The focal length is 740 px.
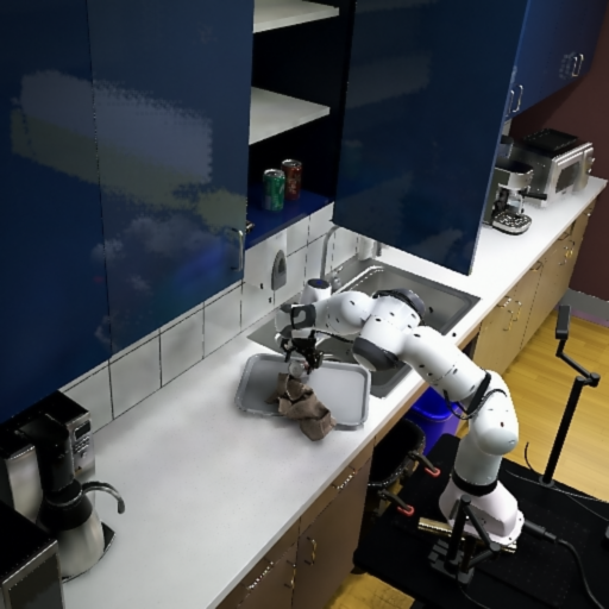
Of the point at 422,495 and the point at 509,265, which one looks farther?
the point at 509,265

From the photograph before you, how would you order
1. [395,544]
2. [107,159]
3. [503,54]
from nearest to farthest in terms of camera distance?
1. [107,159]
2. [503,54]
3. [395,544]

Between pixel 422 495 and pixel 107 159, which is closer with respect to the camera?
pixel 107 159

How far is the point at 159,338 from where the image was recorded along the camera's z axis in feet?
7.32

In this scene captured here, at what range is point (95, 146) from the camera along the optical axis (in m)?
1.26

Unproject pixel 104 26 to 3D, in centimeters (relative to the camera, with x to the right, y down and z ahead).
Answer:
(-32.3, -44.7, 118.9)

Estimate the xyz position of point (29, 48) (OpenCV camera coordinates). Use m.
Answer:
(-0.405, -0.377, 1.087)

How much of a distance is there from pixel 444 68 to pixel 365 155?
0.32 m

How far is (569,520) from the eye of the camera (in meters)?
2.03

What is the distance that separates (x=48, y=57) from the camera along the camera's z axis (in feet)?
3.68

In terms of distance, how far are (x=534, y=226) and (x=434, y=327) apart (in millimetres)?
994

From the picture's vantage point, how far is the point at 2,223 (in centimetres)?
115.6

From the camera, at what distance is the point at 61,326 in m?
1.34

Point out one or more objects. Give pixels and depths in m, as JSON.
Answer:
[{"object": "steel coffee carafe", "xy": [76, 522], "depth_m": 1.649}, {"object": "cabinet door", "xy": [545, 274], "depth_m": 3.860}, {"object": "cupboard door", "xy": [441, 154], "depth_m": 1.815}]

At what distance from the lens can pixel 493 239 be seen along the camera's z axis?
136.14 inches

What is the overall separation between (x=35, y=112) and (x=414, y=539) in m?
1.41

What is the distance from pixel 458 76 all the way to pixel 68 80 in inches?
36.58

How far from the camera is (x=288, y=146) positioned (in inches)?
82.48
